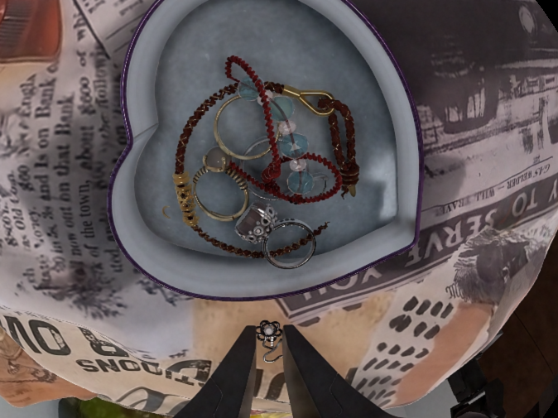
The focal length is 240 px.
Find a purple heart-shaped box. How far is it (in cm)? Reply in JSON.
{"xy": [193, 277], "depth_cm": 9.5}
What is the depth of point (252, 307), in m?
0.13
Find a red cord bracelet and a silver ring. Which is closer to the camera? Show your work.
Red cord bracelet: pixel (252, 85), depth ≈ 5.4 cm
Silver ring: pixel (247, 224), depth ≈ 7.7 cm
Depths: 5.4 < 7.7
Closer: red cord bracelet
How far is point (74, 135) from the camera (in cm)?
8.1
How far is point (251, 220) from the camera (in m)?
0.08
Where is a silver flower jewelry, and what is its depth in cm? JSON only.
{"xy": [270, 330], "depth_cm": 8.8}
